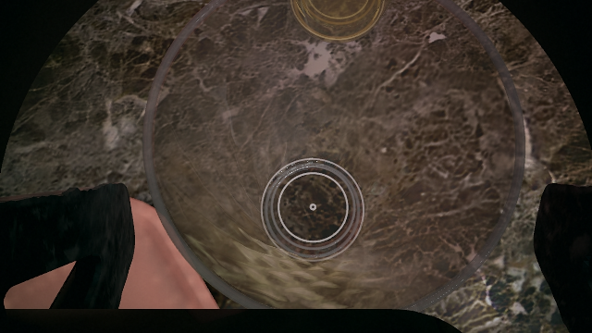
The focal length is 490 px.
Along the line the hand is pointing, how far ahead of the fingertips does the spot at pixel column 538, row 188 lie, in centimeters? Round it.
13 centimeters
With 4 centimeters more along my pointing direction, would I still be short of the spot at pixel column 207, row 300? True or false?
True
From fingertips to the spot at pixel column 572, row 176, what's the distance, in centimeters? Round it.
19 centimeters
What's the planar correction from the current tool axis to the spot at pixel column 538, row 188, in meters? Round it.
Right 0.12 meters, down 0.06 meters
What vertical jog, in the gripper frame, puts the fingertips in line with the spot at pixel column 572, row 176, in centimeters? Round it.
Down 5 centimeters
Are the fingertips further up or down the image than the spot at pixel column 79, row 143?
Down
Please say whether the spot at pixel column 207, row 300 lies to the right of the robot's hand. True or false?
False
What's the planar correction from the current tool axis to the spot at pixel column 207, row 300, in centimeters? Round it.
Left 5 centimeters, down 9 centimeters
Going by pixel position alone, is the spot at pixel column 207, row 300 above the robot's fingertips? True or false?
False
